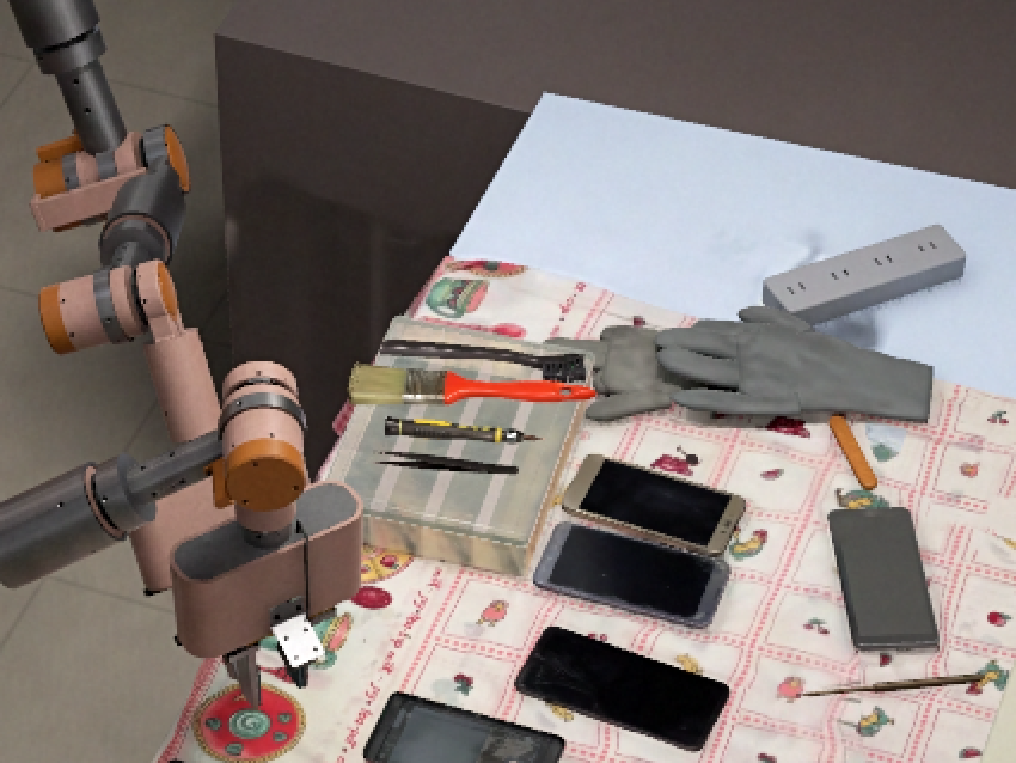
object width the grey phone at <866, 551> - 0.07m
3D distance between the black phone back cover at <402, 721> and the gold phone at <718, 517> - 0.35m
